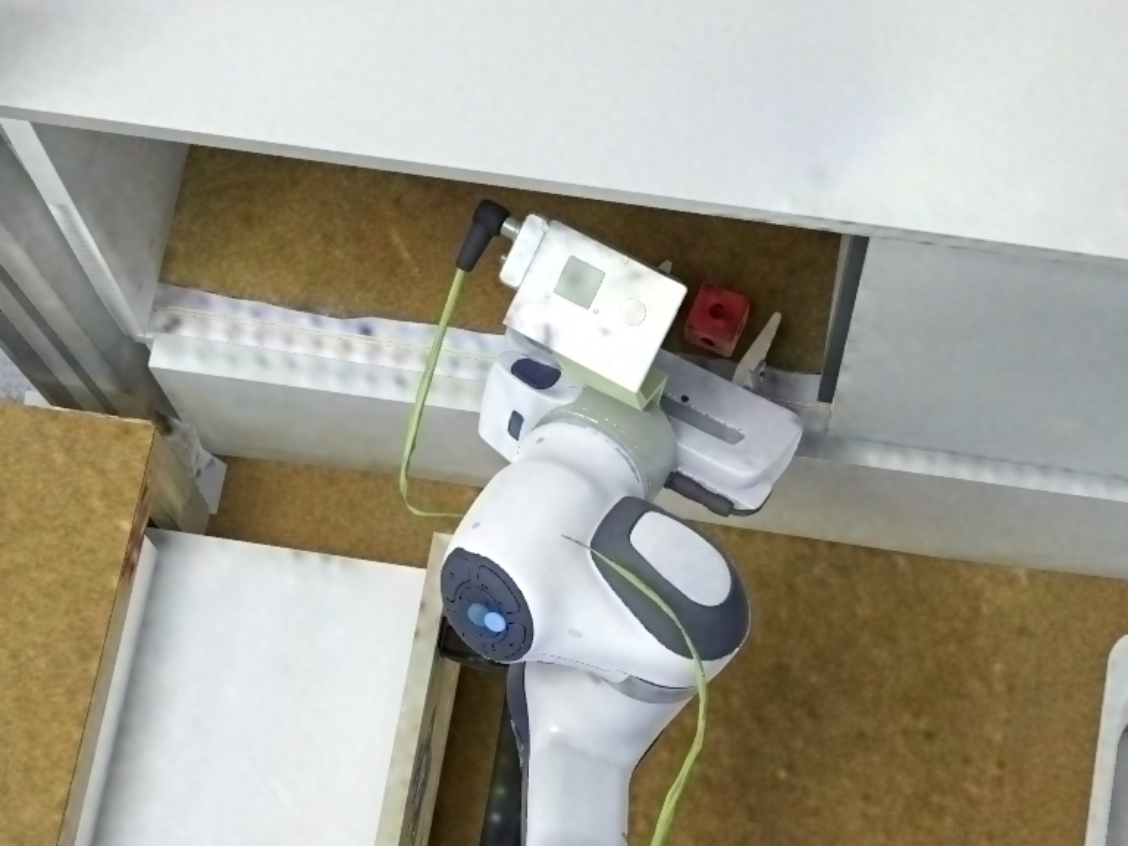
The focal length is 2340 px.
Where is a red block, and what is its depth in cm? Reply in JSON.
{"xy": [727, 310], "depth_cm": 158.1}
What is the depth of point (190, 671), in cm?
170.2
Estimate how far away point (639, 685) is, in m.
1.373
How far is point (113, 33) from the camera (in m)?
1.270
